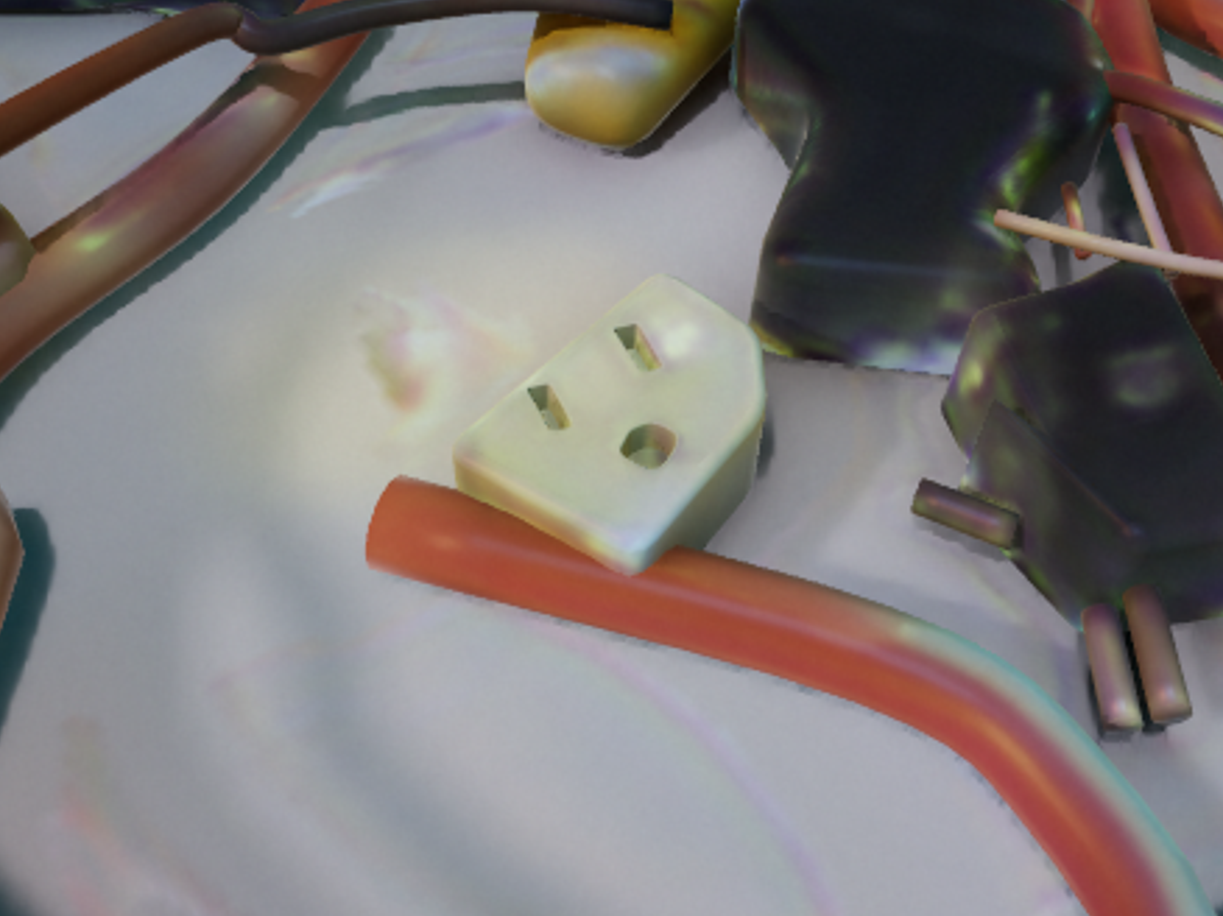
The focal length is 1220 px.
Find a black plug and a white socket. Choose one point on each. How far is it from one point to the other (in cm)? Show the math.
Black plug: pixel (1176, 478), depth ≈ 12.2 cm
White socket: pixel (618, 442), depth ≈ 12.2 cm
Offset in the image plane ≈ 5.6 cm
Depth offset = 12.2 - 12.2 = 0.0 cm
Total distance = √(offset in the image plane² + depth offset²) = √(5.6² + 0.0²) = 5.6 cm
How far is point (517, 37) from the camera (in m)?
0.198
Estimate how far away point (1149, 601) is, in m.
0.120
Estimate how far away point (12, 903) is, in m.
0.101
